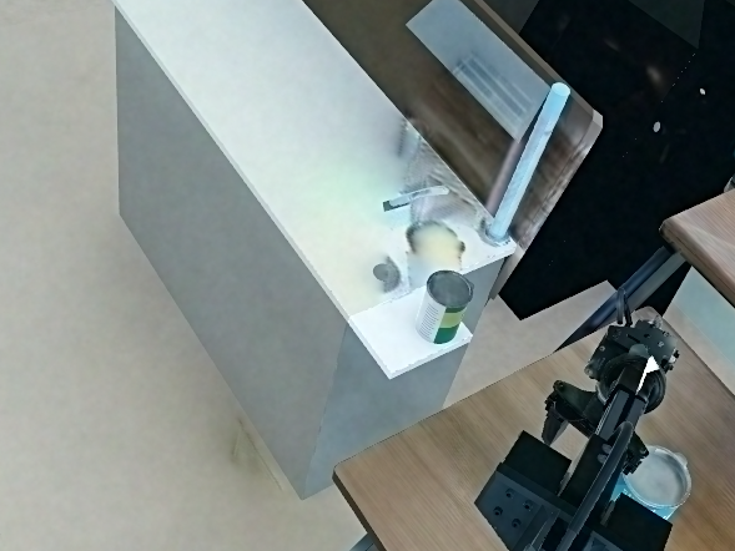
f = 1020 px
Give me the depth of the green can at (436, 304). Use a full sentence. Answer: The distance between the camera and the green can at (436, 304) comes out to 1.26 meters.
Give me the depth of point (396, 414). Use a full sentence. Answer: The distance between the camera and point (396, 414) comes out to 1.70 meters.
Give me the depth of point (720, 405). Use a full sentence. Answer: The distance between the camera and point (720, 405) comes out to 1.11 meters.
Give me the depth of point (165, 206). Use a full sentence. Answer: The distance between the camera and point (165, 206) comes out to 1.82 meters.
